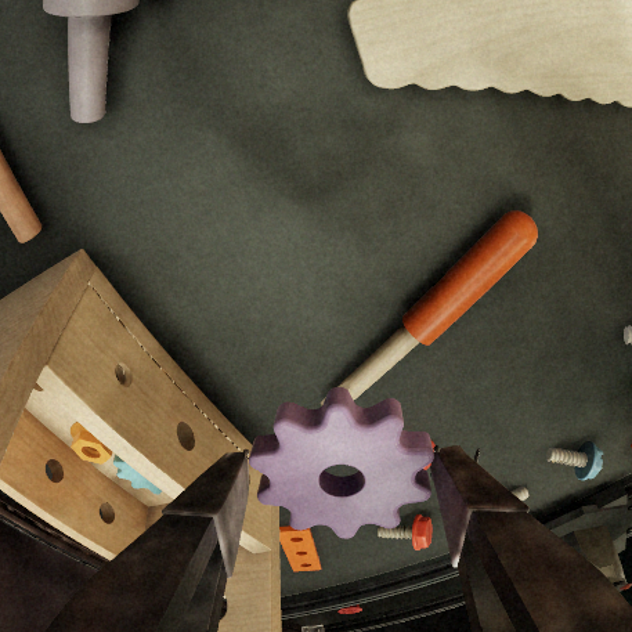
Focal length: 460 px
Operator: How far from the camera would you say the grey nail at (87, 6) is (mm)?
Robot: 107 mm
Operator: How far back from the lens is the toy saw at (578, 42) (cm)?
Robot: 13.9 cm
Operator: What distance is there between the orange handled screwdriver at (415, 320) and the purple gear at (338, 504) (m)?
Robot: 0.109 m
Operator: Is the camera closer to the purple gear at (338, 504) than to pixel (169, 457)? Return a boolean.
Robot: True
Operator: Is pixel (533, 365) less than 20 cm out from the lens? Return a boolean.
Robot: False
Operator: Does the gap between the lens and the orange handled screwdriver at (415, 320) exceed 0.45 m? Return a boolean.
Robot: False
